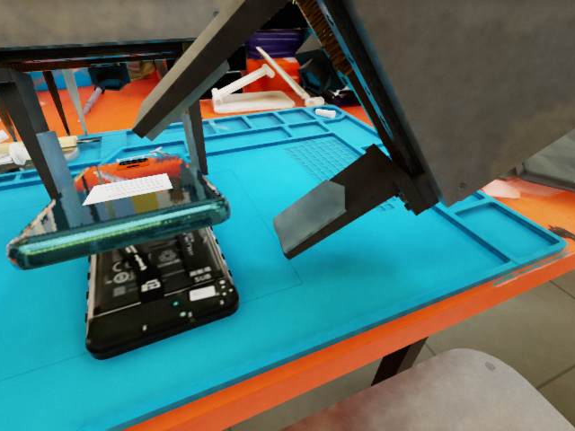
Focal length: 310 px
I want the depth gap: how far behind the phone back cover at pixel (68, 229) is the spot at (473, 262)? -> Behind the phone back cover at pixel (68, 229), at a greater camera distance, sits the spot at (473, 262), by 98 millimetres.
I want the depth gap: how far behind the spot at (169, 181) is the spot at (247, 283)? -> Behind the spot at (169, 181), at a greater camera distance, sits the spot at (247, 283), by 27 millimetres.
I want the depth gap: how far behind the spot at (435, 105) is the white phone stand at pixel (222, 101)? -> Behind the spot at (435, 105), at a greater camera distance, sits the white phone stand at pixel (222, 101), by 290 millimetres.
I want the depth gap: how far behind the spot at (179, 338) is the spot at (506, 214)? -> Behind the spot at (179, 338), at a greater camera distance, sits the spot at (506, 214), by 90 millimetres.
What's the distance from my viewpoint to the spot at (407, 203)? -> From where the picture was taken, the spot at (407, 203) is about 158 millimetres away.
Let me check the distance from the white phone stand at pixel (222, 101) to the phone back cover at pixel (68, 229). -> A string stretched from the white phone stand at pixel (222, 101) to the phone back cover at pixel (68, 229) would measure 345 millimetres.
